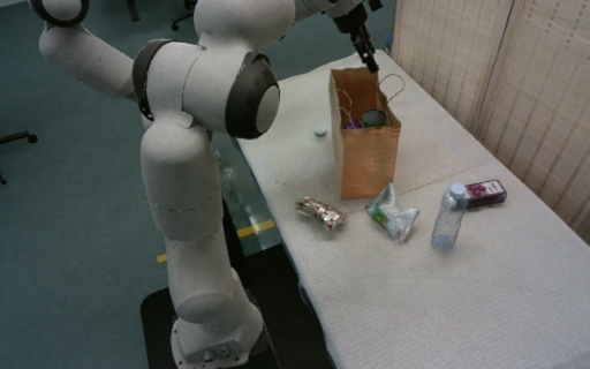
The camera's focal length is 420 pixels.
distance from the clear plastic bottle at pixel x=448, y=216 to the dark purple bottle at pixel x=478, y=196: 0.22 metres.
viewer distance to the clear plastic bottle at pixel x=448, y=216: 1.01 metres.
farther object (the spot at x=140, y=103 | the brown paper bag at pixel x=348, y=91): The brown paper bag at pixel x=348, y=91.
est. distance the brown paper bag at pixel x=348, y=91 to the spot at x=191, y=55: 0.81 metres.
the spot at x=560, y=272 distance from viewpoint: 1.05 metres.
